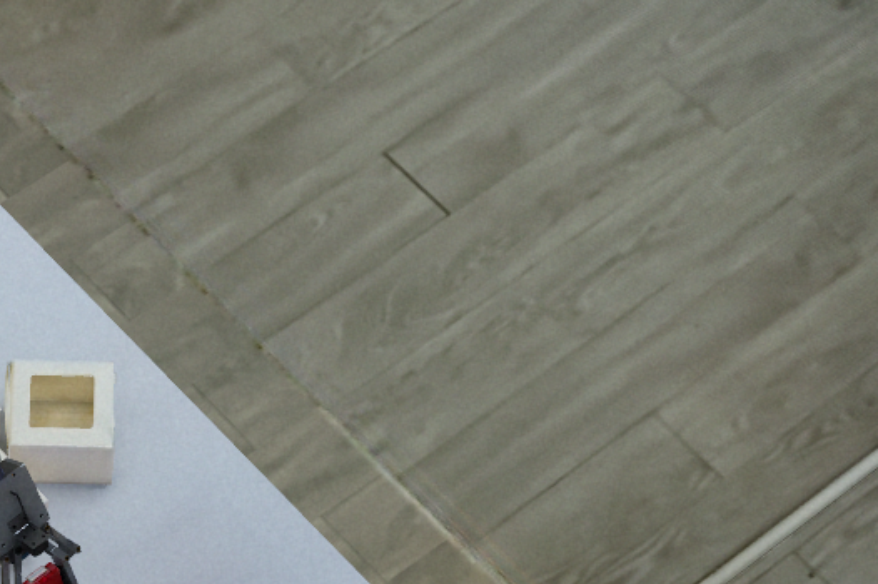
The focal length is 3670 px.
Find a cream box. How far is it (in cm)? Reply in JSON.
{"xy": [74, 441], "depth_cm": 460.3}
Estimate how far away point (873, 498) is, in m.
5.76
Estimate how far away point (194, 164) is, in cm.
603.3
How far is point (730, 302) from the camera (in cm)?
594.5
